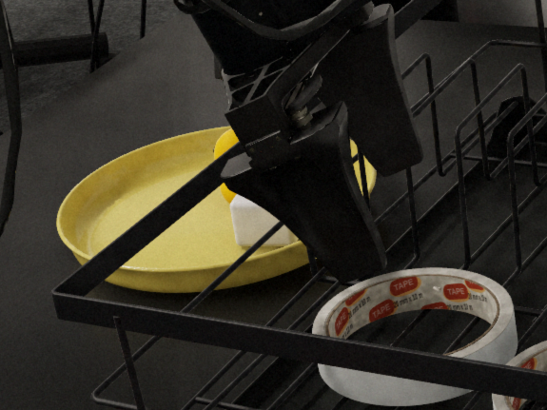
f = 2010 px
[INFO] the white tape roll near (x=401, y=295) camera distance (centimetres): 95.2
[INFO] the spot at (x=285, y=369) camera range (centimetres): 97.4
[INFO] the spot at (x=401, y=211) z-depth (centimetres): 113.8
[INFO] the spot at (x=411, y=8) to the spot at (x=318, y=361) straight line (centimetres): 34.3
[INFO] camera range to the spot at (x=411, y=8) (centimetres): 106.4
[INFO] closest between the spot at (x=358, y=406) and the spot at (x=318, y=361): spot at (x=318, y=361)
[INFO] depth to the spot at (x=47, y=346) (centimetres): 106.1
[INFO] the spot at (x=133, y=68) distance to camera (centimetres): 140.4
